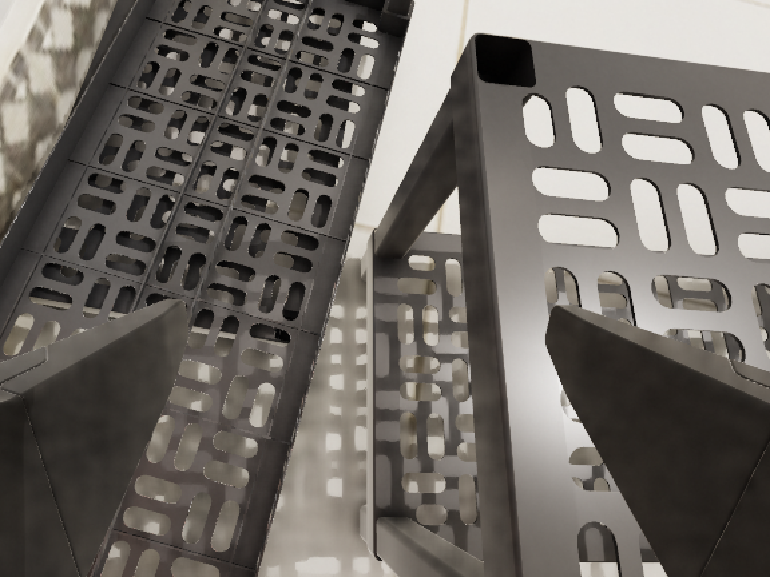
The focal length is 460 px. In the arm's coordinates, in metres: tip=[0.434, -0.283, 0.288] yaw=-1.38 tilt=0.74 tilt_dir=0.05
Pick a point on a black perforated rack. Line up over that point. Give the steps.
Black perforated rack: pixel (153, 18)
Where the gripper would land: (305, 393)
Offset right in the image ≈ -0.140 m
Offset up in the image ≈ 0.310 m
Image right, in the arm's axes = (cos(yaw), sin(yaw)) = (cos(-1.38), sin(-1.38)) = (0.190, -0.982)
Image up, in the arm's axes = (-sin(yaw), cos(yaw)) = (0.982, 0.190)
Move = offset right × image right + offset up × image up = -0.140 × (0.190, -0.982) + 0.310 × (0.982, 0.190) = (0.278, 0.196) m
Goal = tip + move = (0.434, -0.283) + (0.278, 0.196) = (0.712, -0.087) m
Length of the move = √(0.278² + 0.196²) = 0.340 m
Lined up before the move (within 0.02 m)? 0.340 ≥ 0.02, so no
